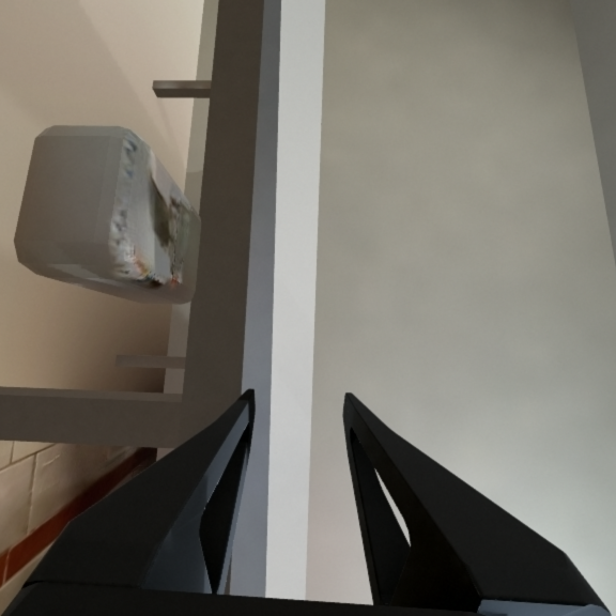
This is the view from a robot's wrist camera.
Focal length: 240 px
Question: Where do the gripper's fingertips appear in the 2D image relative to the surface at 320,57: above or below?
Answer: The gripper's fingertips appear below the surface at 320,57 in the 2D image.

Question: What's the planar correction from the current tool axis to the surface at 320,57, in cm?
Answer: You'd move 0.5cm right and 13.8cm up.

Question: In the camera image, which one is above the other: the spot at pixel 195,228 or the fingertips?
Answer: In the camera image, the spot at pixel 195,228 is above the fingertips.

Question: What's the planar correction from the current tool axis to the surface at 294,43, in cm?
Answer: Go 0.5cm left and 14.2cm up.

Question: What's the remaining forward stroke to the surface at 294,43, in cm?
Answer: 3.3cm from the fingertips.

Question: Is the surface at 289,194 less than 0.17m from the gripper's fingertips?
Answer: Yes.

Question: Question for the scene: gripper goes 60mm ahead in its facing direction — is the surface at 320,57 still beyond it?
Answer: No.

